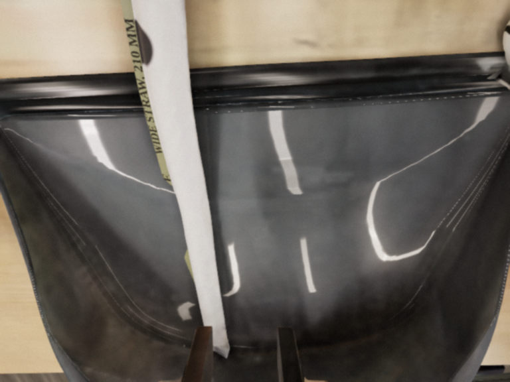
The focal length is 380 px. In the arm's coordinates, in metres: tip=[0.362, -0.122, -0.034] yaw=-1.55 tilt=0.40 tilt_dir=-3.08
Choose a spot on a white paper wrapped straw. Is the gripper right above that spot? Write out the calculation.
White paper wrapped straw: pixel (177, 150)
Spot straight below the gripper: (245, 238)
Gap right in the image ≈ -0.027 m
Gap up in the image ≈ 0.067 m
Image right, in the arm's axes = (cos(yaw), sin(yaw)) = (cos(-1.55), sin(-1.55)) = (0.021, -1.000)
Image up, in the arm's axes = (-sin(yaw), cos(yaw)) = (1.000, 0.021)
Move = gap right × image right + gap up × image up = -0.027 × (0.021, -1.000) + 0.067 × (1.000, 0.021) = (0.066, 0.028) m
Target = tip + move = (0.362, -0.122) + (0.066, 0.028) = (0.428, -0.094) m
Length of the move = √(0.066² + 0.028²) = 0.072 m
Lined up (within 0.02 m)? 0.072 ≥ 0.02, so no
